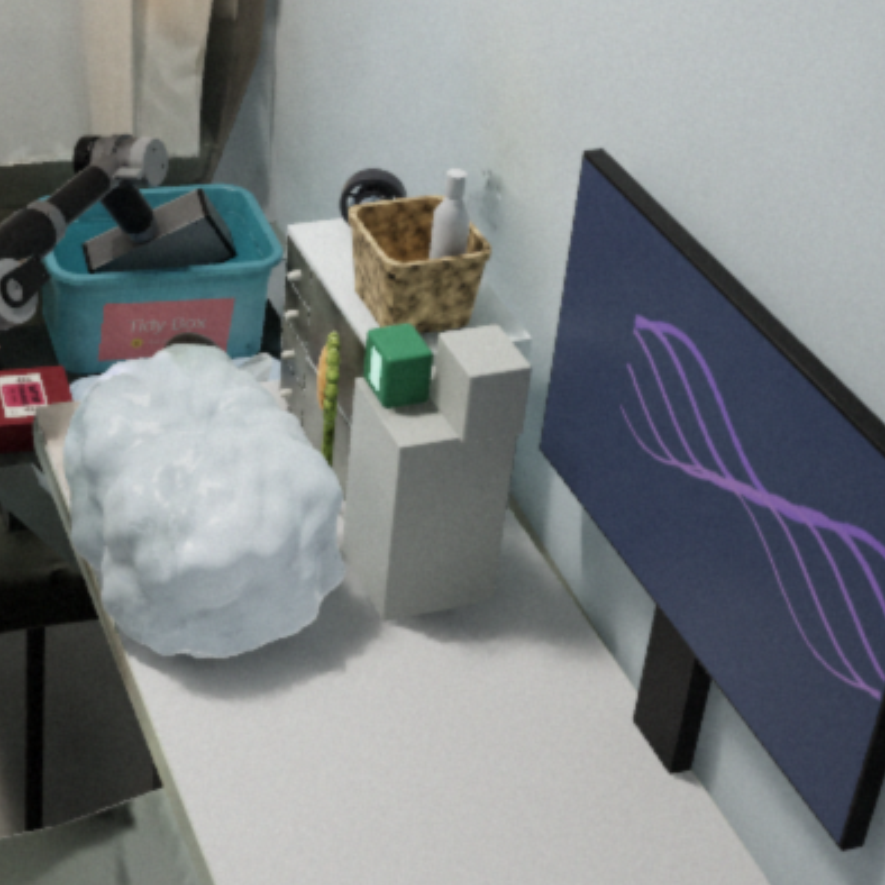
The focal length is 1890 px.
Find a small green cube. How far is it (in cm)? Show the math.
Pixel: (394, 353)
Edge pixels: (398, 325), (398, 405)
Apparent span = 405 - 325 = 80 px
Real span ≈ 6.5 cm
Depth = focal length × real span / apparent span = 1890 × 6.5 / 80 = 153.6 cm
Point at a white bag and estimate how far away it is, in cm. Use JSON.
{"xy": [236, 549], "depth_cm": 143.6}
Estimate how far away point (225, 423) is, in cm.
154.6
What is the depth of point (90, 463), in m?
1.522
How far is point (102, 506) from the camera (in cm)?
152.4
